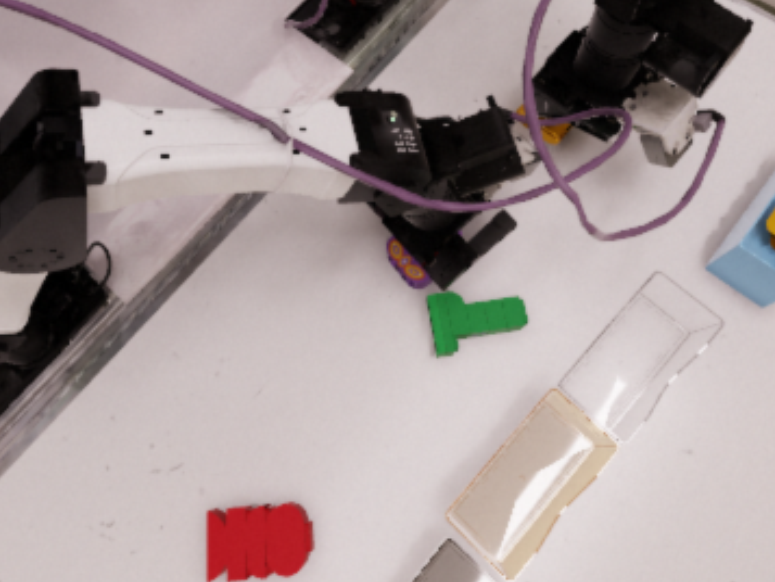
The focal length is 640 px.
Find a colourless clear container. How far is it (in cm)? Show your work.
Position in the image: (615, 359)
Edge pixels: (589, 416), (693, 295)
Size in the image = √((693 − 589)² + (416 − 295)²) = 160 px
Physical size ≈ 16.3 cm
Distance = focal length × physical size / size in the image = 640 × 16.3 / 160 = 65.2 cm
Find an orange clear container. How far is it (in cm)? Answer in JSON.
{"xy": [543, 441], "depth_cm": 66.4}
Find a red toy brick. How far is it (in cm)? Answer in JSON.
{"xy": [285, 524], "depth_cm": 63.3}
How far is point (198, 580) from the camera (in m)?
0.651
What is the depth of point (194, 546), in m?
0.663
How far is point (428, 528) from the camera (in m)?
0.649
